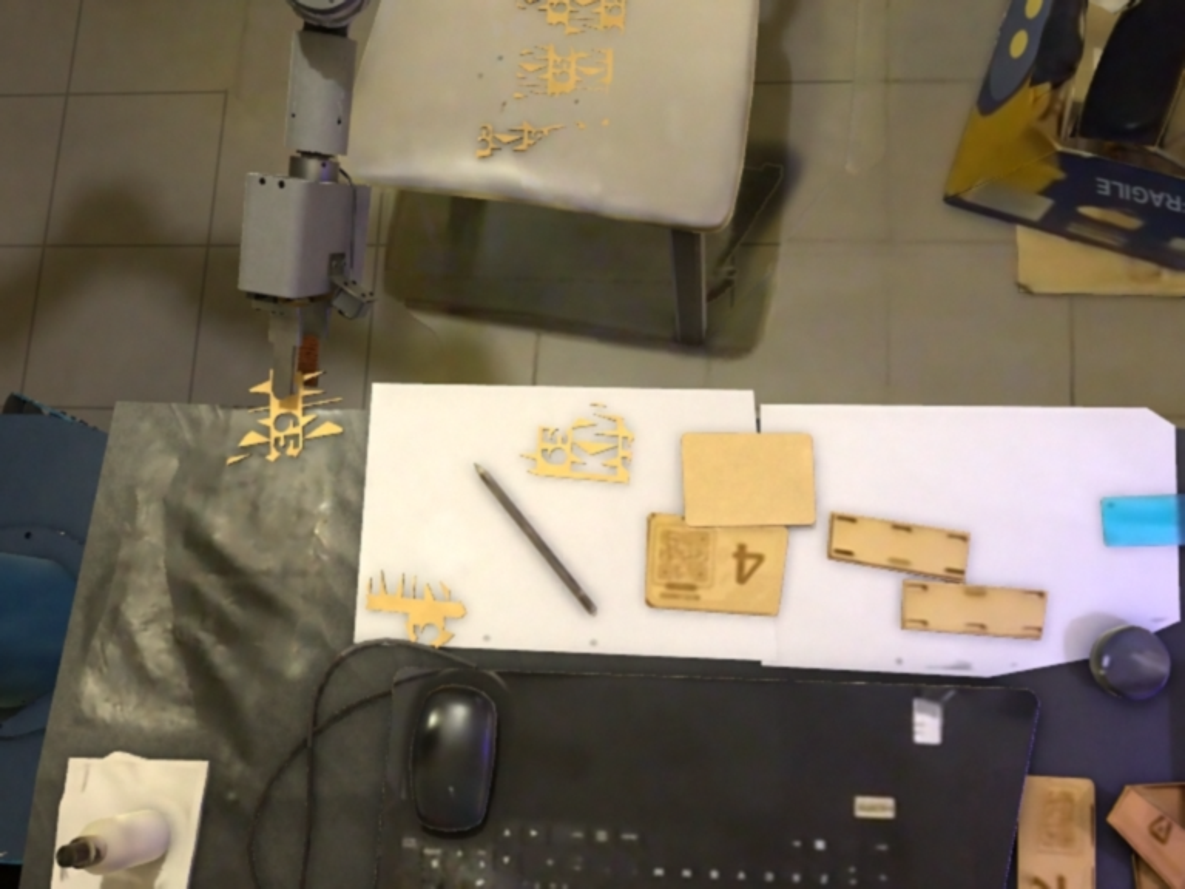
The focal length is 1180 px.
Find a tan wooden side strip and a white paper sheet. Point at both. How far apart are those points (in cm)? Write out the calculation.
Tan wooden side strip: at (887, 542), depth ≈ 85.2 cm
White paper sheet: at (1034, 476), depth ≈ 85.6 cm
Gap across the image ≈ 11.7 cm
Depth gap = 85.6 − 85.2 = 0.4 cm
Total distance = √(gap across the image² + depth gap²) = √(11.7² + 0.4²) = 11.7 cm
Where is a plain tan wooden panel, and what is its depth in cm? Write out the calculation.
Pixel: (776, 485)
Opposite edges: (683, 480), (814, 478)
Span in the image = √((814 − 683)² + (480 − 478)²) = 131 px
True span ≈ 9.6 cm
Distance from the camera = focal length × true span / span in the image = 1180 × 9.6 / 131 = 86.5 cm
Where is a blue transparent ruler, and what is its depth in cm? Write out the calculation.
Pixel: (1167, 517)
Opposite edges: (1142, 495), (1142, 545)
Span in the image = 545 − 495 = 50 px
True span ≈ 3.6 cm
Distance from the camera = focal length × true span / span in the image = 1180 × 3.6 / 50 = 85.0 cm
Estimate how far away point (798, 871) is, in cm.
79.4
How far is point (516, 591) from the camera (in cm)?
87.5
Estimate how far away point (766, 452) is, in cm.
87.6
